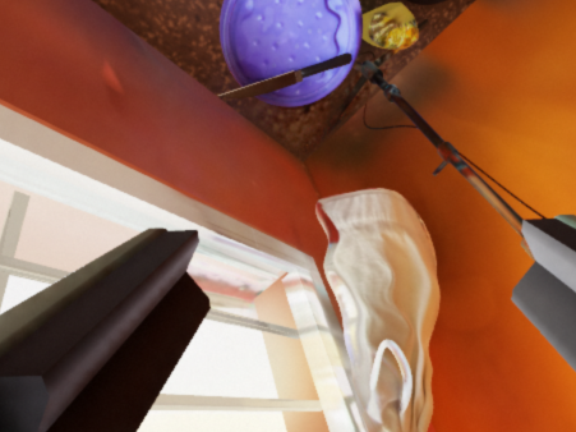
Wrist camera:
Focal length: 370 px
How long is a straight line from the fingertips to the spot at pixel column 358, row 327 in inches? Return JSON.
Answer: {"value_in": 16.2}
